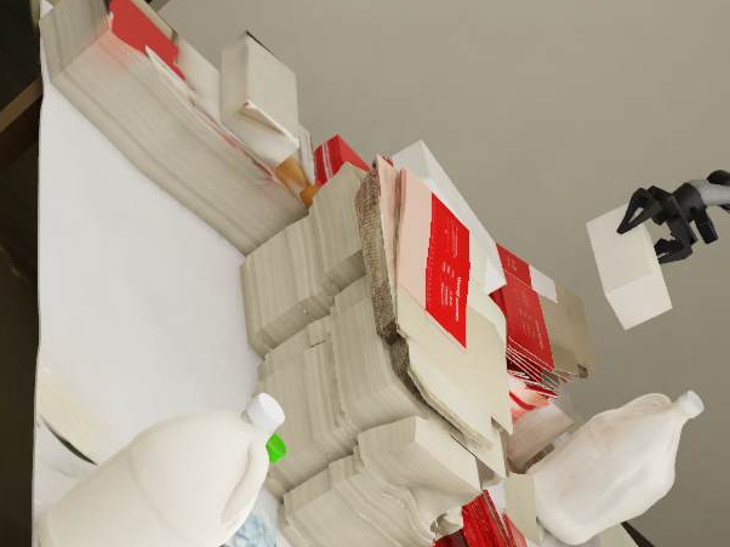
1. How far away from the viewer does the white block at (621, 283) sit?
4.06 metres
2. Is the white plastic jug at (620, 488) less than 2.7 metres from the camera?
No
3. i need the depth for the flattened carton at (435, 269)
3.52 metres
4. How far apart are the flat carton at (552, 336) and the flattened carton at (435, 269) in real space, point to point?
0.67 metres
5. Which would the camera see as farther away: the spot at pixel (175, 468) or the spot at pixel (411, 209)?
The spot at pixel (411, 209)
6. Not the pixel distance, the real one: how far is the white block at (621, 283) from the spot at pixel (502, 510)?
0.41 metres
